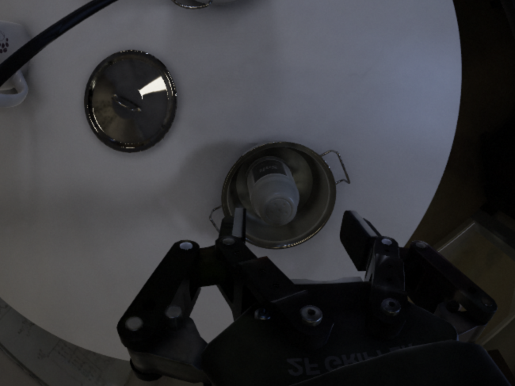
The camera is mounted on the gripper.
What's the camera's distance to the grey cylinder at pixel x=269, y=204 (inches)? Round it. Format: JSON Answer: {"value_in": 7}
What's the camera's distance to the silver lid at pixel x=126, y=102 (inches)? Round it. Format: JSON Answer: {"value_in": 9}
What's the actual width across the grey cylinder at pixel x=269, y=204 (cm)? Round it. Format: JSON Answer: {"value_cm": 4}
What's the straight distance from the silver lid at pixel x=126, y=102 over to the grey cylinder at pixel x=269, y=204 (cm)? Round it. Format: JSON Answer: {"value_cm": 16}
